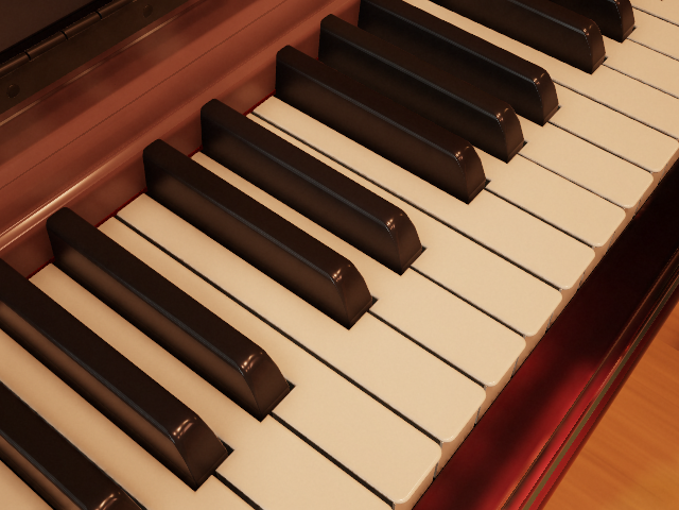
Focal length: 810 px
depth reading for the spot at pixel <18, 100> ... 9.3 inches
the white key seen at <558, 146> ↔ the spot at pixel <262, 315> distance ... 5.3 inches
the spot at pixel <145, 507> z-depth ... 8.7 inches
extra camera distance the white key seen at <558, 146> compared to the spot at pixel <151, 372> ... 2.5 inches
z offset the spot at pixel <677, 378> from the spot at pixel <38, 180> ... 33.6 inches
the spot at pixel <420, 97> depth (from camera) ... 12.5 inches
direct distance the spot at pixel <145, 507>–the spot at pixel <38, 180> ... 4.2 inches
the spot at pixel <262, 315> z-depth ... 10.3 inches
